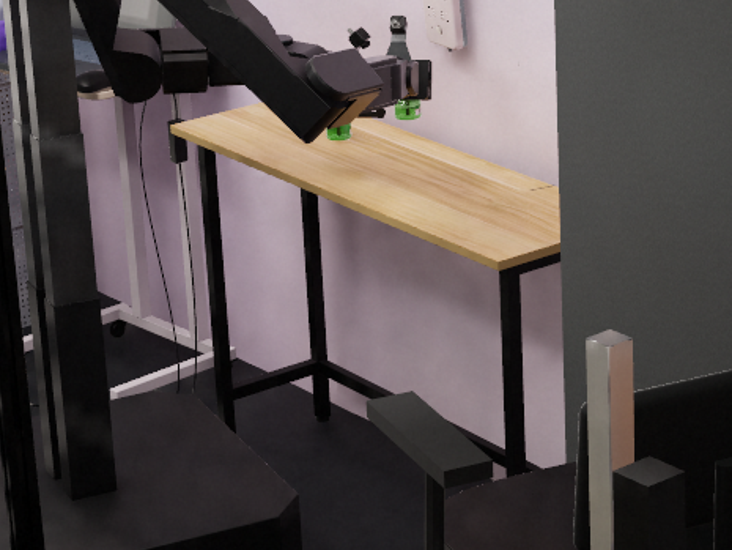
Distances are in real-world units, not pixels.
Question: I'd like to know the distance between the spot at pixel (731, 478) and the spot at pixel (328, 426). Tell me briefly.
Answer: 1.97 metres or so.

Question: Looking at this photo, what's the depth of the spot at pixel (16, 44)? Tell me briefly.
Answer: About 4.21 metres.

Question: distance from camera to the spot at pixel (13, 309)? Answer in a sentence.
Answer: That's 3.56 metres.

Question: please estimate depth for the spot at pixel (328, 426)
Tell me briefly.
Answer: Looks like 5.23 metres.

